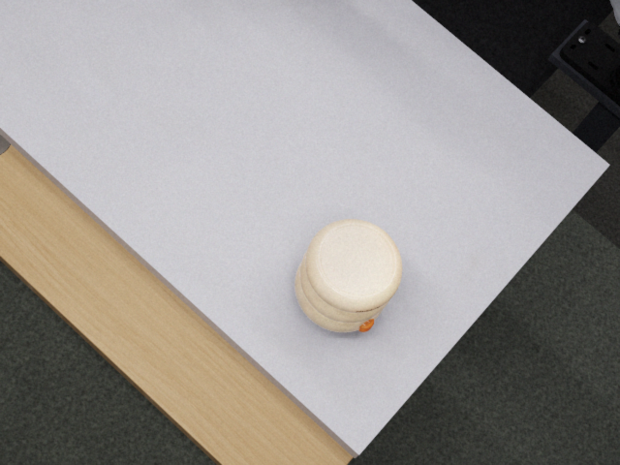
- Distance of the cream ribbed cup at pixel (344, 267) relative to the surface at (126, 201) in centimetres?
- ~27cm
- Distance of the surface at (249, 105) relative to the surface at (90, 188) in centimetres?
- ~22cm
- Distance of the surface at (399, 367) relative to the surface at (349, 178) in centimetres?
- ~23cm
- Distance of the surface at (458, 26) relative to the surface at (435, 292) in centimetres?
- ~54cm
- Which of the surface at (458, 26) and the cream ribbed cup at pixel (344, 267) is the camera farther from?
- The surface at (458, 26) sits farther back.
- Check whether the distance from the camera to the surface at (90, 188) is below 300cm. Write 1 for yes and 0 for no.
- 1
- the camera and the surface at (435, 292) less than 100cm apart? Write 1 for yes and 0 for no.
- 0
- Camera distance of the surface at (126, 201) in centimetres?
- I'd estimate 120cm.
